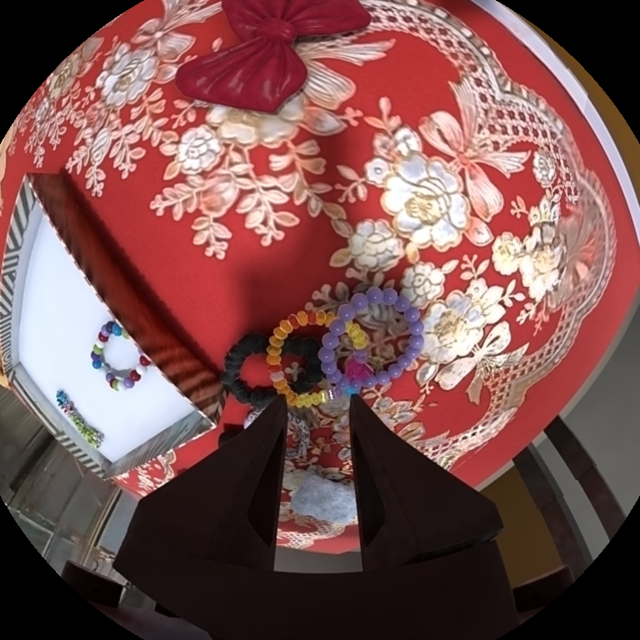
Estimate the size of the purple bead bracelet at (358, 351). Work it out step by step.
Physical size: about 6.8 cm
Edges: (330, 381), (409, 301)
Size in the image = sqrt((409 - 330)^2 + (381 - 301)^2) = 112 px
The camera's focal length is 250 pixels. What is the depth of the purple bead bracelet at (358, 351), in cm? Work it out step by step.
Depth = focal length * physical size / size in the image = 250 * 6.8 / 112 = 15.2 cm
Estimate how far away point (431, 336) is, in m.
0.156
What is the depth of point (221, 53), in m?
0.072
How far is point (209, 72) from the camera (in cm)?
7.5
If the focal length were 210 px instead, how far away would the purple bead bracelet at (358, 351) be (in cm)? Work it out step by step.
Depth = focal length * physical size / size in the image = 210 * 6.8 / 112 = 12.8 cm
